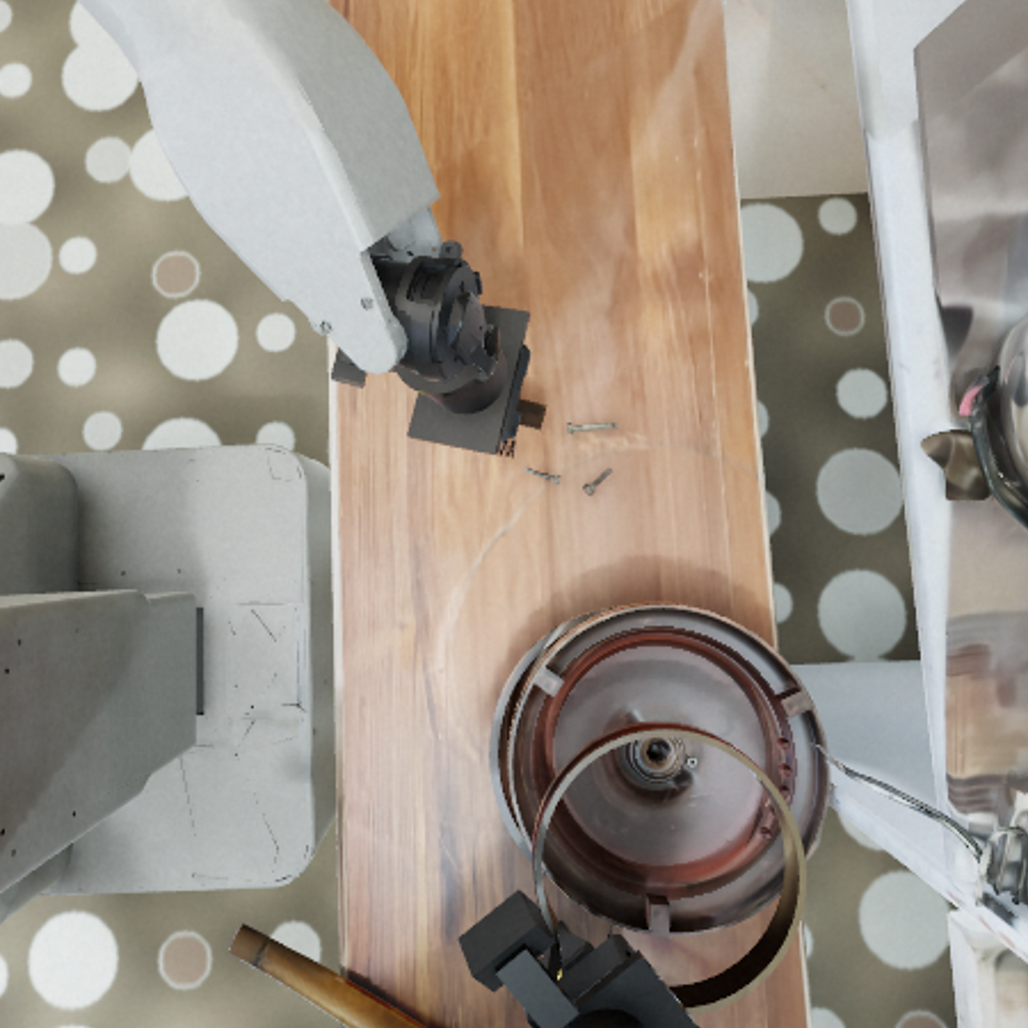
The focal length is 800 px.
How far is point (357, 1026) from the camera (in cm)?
61.5
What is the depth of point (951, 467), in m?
0.45
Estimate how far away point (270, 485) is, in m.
0.95
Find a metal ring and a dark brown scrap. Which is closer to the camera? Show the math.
Metal ring: pixel (784, 914), depth ≈ 53.2 cm
Dark brown scrap: pixel (962, 480), depth ≈ 44.5 cm
Compare the depths: 44.5 < 53.2
Closer to the camera: dark brown scrap
